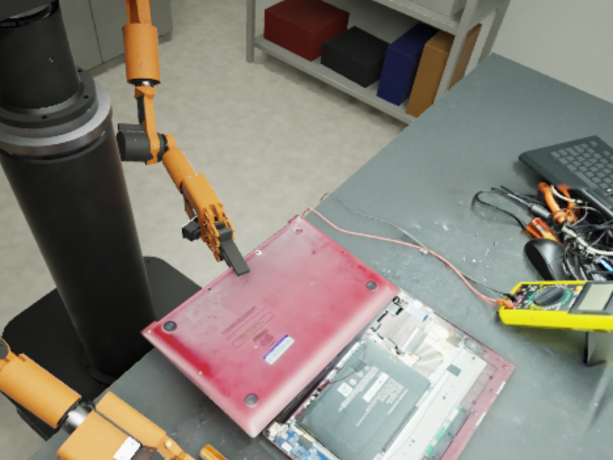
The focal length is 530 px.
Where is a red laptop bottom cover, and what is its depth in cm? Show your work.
Location: (318, 283)
Edge pixels: (228, 269), (325, 366)
Apparent size = √((325 - 228)² + (366 - 269)²) = 137 px
Physical size ≈ 21.7 cm
Distance from the camera = focal length · physical size / apparent size = 530 · 21.7 / 137 = 83.9 cm
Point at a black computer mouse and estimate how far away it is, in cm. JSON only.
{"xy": [553, 256], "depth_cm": 93.2}
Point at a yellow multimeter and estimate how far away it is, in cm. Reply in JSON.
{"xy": [604, 303], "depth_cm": 76.8}
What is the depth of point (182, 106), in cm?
239.1
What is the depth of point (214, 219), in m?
0.86
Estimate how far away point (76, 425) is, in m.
0.58
